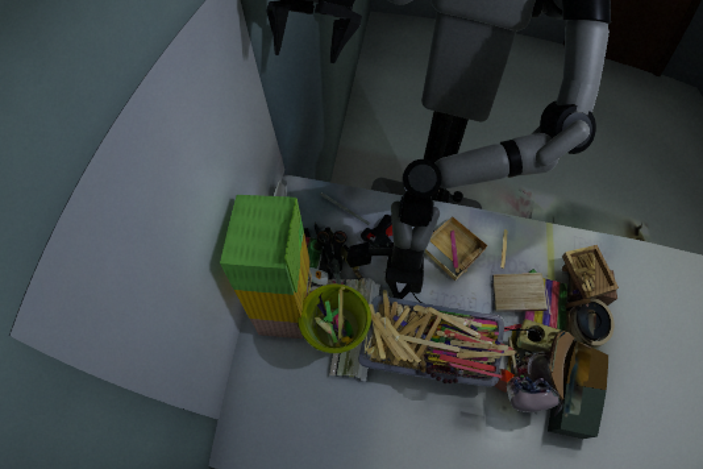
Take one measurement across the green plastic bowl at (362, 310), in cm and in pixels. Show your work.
Physical size ~ 12.8 cm
Edges: (297, 318), (371, 318)
Size in the image = 371 - 297 = 74 px
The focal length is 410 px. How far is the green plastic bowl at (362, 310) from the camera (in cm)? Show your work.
Depth = focal length * physical size / size in the image = 410 * 12.8 / 74 = 70.9 cm
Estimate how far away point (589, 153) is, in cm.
206.1
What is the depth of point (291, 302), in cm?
65.2
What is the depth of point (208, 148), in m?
0.54
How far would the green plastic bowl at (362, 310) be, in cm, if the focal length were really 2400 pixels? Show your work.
Depth = focal length * physical size / size in the image = 2400 * 12.8 / 74 = 415.1 cm
